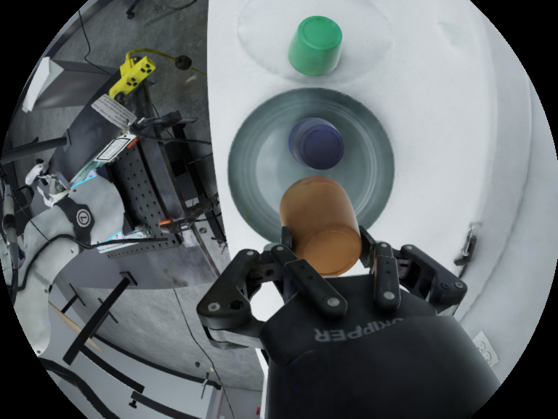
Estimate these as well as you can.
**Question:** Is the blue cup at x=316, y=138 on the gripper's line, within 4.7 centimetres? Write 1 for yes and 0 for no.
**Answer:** 0

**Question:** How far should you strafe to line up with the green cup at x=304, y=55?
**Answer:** About 0.9 centimetres to the left, I think.

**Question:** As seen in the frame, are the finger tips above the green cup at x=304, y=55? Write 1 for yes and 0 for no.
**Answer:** 0.

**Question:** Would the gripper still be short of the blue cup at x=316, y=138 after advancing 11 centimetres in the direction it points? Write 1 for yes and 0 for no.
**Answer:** 0

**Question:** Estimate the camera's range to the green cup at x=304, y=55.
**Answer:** The depth is 18.4 centimetres.

